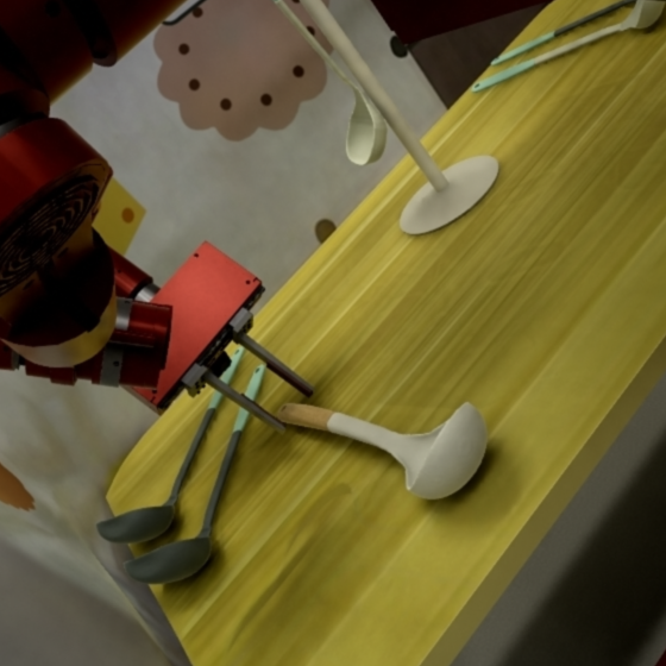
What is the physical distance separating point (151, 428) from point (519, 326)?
1.792ft

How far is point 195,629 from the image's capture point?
0.671 m

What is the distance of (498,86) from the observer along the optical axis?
112.1 centimetres

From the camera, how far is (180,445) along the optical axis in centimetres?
94.2

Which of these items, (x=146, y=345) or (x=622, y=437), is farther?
(x=622, y=437)

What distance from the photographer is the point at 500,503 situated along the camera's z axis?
55.3cm

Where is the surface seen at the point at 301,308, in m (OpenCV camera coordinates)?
(-0.040, -0.031, 1.003)

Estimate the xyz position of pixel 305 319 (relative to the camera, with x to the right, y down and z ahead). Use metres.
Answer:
(-0.035, -0.017, 0.973)

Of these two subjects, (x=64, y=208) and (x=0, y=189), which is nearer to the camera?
(x=0, y=189)

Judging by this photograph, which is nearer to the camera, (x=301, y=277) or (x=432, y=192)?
(x=432, y=192)

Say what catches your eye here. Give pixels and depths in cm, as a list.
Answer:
- white ladle (421, 456): 62.9 cm
- white utensil rack (478, 175): 93.3 cm
- gray ladle (545, 37): 112.0 cm

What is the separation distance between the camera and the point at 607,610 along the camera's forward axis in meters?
1.278

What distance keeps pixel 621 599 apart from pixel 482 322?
78.3 cm

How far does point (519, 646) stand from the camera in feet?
4.377

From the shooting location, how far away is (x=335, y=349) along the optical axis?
868 millimetres

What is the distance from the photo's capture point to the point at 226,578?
2.279 feet

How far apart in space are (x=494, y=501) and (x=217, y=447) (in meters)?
0.404

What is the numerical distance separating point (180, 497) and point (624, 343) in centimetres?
49.8
